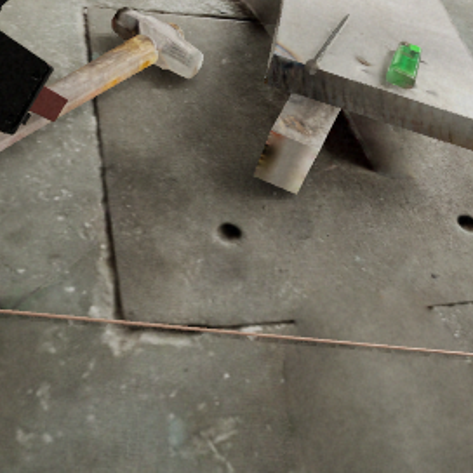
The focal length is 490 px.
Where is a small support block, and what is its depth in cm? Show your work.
Pixel: (303, 136)
Edges: (272, 184), (315, 100)
Apparent span = sqrt((315 - 272)^2 + (184 - 100)^2) = 94 px
Real span: about 7.4 cm
Depth = focal length * real span / apparent span = 490 * 7.4 / 94 = 38.6 cm
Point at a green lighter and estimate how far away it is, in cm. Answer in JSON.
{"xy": [406, 58], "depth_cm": 40.7}
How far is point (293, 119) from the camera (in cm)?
37.2
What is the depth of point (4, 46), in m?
0.225
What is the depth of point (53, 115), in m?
0.348
